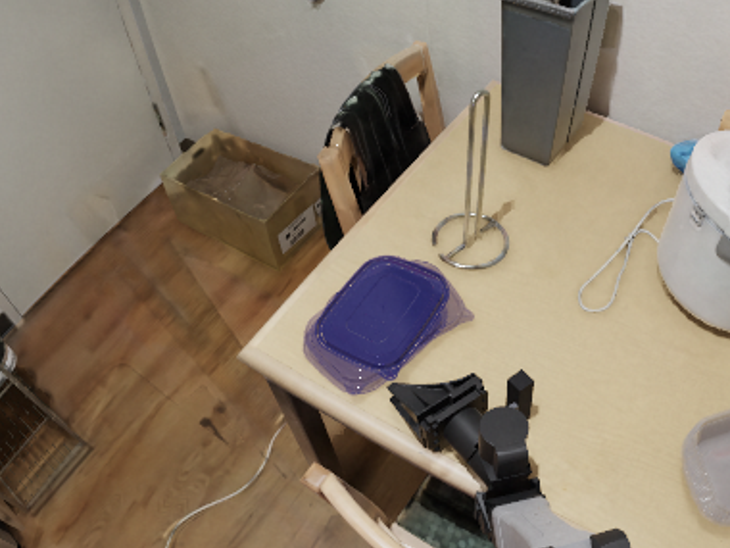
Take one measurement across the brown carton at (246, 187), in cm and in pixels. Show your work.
Real span: about 38.4 cm
Edges: (220, 241), (266, 148)
Span in the image = sqrt((266 - 220)^2 + (241 - 148)^2) = 104 px
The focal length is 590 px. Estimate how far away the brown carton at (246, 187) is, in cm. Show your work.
Distance = focal length * real span / span in the image = 590 * 38.4 / 104 = 217.8 cm
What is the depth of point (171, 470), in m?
1.608
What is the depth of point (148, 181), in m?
2.328
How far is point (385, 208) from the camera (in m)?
1.087
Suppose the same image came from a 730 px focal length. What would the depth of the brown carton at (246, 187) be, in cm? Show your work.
Distance = focal length * real span / span in the image = 730 * 38.4 / 104 = 269.5 cm
